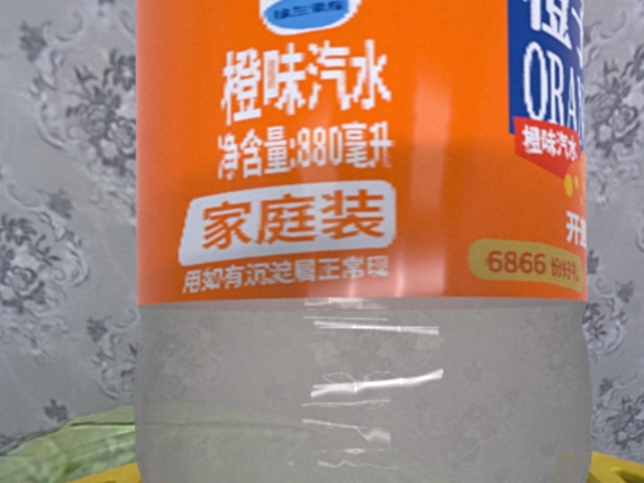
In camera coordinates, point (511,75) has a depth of 2.6 inches.
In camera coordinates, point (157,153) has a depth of 2.9 inches.
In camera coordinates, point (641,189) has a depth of 11.3 inches.
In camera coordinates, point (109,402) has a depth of 11.3 inches.
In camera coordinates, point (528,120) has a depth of 2.6 inches.
